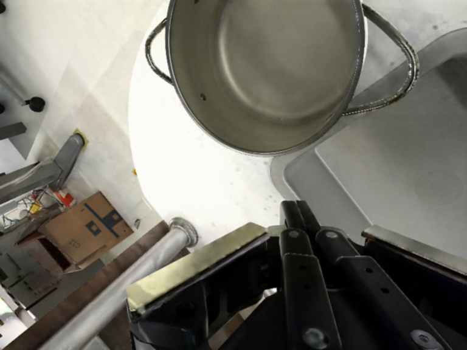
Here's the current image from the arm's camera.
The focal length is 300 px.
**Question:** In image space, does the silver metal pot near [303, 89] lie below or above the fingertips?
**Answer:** above

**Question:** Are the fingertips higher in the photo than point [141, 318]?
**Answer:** yes

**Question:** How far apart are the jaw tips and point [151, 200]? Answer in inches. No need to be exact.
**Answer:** approx. 10 inches

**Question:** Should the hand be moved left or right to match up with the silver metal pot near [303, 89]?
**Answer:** right

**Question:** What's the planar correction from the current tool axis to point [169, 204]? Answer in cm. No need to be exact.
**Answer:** left by 12 centimetres / down by 8 centimetres

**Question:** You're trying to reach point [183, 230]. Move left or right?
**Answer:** left

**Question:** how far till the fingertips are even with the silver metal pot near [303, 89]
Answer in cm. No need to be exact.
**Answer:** approx. 9 centimetres

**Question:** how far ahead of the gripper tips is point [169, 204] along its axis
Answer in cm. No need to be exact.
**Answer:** approx. 19 centimetres

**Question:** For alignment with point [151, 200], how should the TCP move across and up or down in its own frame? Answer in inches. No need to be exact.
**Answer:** left by 6 inches / down by 3 inches

